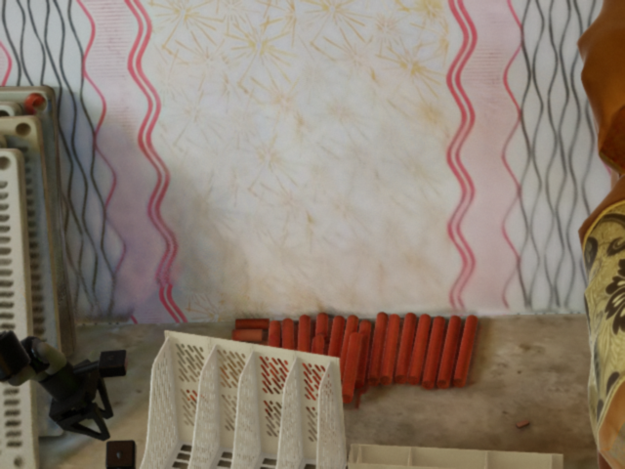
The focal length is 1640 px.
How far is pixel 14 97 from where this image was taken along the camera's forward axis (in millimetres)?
3140

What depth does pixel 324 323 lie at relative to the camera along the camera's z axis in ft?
11.280

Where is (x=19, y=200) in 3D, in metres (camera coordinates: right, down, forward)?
(-0.536, -0.062, 3.000)

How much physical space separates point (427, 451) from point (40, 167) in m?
0.896

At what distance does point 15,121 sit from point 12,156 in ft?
0.351

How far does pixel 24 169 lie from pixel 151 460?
0.585 m

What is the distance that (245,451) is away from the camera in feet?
9.961

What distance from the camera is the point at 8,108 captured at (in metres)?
3.092

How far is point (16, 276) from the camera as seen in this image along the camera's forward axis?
3034 mm

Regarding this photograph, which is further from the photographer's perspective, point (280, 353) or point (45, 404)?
point (45, 404)

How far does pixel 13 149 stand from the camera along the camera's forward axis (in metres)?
3.006

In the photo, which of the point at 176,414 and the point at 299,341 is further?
the point at 299,341

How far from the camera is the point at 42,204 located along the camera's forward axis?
10.181ft

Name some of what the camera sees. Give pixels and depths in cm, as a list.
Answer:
- cream perforated rack [239, 348]: 301.2 cm
- red cylindrical rod [373, 379]: 328.7 cm
- white plastic rack [258, 455]: 312.9 cm

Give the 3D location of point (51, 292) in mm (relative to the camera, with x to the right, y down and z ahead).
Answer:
(-500, 111, 3146)

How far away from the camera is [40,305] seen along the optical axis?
3153 millimetres

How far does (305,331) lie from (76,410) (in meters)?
0.941
